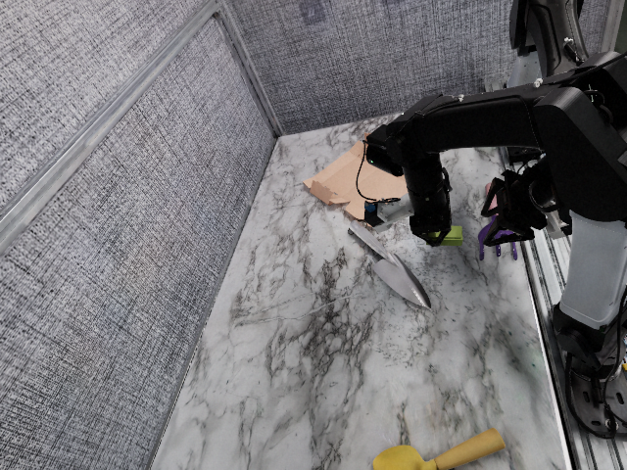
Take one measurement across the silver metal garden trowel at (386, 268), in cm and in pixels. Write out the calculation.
Real size ~ 6.2 cm
Edges: (379, 276), (399, 257)
Size in the image = sqrt((399 - 379)**2 + (276 - 257)**2) = 28 px
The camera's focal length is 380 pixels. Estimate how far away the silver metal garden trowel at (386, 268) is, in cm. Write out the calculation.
Distance from the camera = focal length * real size / size in the image = 380 * 6.2 / 28 = 84.1 cm
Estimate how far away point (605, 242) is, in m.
0.386
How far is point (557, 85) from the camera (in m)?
0.345
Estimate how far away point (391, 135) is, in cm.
52.8
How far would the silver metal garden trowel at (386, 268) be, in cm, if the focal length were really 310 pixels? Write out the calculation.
Distance from the camera = focal length * real size / size in the image = 310 * 6.2 / 28 = 68.6 cm
